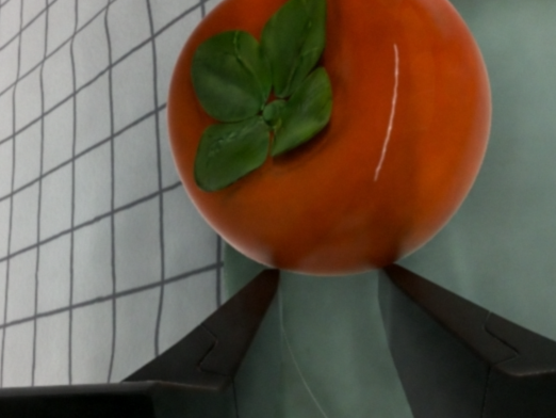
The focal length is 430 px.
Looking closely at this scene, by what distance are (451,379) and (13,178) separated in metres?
0.344

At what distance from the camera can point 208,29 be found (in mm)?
113

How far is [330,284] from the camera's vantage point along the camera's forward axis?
0.152m

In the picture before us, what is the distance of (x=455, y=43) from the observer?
0.278 feet

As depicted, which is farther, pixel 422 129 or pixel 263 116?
pixel 263 116

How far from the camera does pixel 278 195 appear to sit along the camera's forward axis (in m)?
0.090

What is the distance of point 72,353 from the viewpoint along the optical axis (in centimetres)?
24.0

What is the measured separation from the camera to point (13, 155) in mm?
331

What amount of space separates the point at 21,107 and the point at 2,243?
4.07 inches

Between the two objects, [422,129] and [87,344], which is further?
[87,344]

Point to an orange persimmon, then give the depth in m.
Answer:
(316, 105), 0.087 m

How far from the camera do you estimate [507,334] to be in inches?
2.47

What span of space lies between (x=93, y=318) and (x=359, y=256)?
195mm

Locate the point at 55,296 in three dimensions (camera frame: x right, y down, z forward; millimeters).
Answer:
(-134, 54, 262)

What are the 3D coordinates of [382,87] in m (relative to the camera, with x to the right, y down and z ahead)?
(0.020, -0.022, 0.080)

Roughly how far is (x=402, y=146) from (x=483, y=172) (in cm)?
6.5

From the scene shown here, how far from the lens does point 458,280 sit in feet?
0.417

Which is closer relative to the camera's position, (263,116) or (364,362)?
(263,116)
